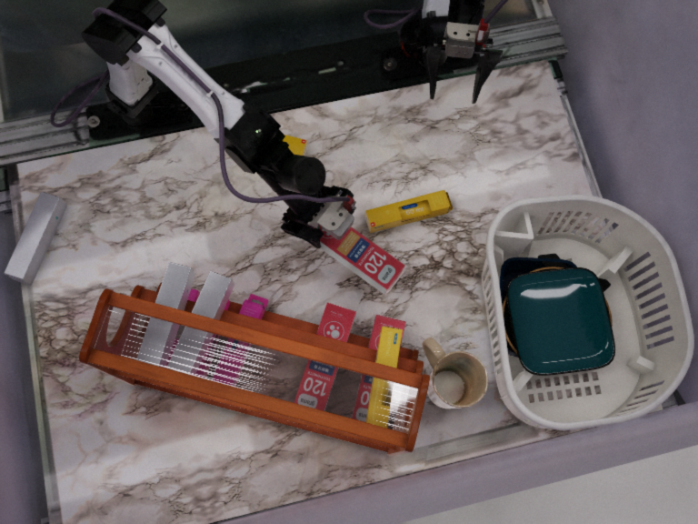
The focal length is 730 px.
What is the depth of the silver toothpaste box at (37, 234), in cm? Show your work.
Actual size ≈ 17.3 cm
Edge pixels: (16, 281), (55, 195)
Size in the image = √((55 - 16)² + (281 - 195)²) = 94 px
Depth = focal length × actual size / size in the image = 730 × 17.3 / 94 = 134.4 cm
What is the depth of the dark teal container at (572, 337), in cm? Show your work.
Actual size ≈ 18.8 cm
Edge pixels: (551, 269), (570, 372)
Size in the image = √((570 - 551)² + (372 - 269)²) = 105 px
Depth = focal length × actual size / size in the image = 730 × 18.8 / 105 = 130.7 cm
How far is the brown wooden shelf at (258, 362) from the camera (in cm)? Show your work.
Actual size ≈ 49.6 cm
Edge pixels: (92, 317), (423, 407)
Size in the image = √((423 - 92)² + (407 - 317)²) = 343 px
Depth = focal length × actual size / size in the image = 730 × 49.6 / 343 = 105.6 cm
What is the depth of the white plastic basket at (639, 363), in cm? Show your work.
Actual size ≈ 39.9 cm
Edge pixels: (571, 194), (604, 425)
Size in the image = √((604 - 571)² + (425 - 194)²) = 233 px
Depth = focal length × actual size / size in the image = 730 × 39.9 / 233 = 125.0 cm
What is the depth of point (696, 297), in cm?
126.9
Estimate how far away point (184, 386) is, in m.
1.046
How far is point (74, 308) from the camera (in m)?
1.368
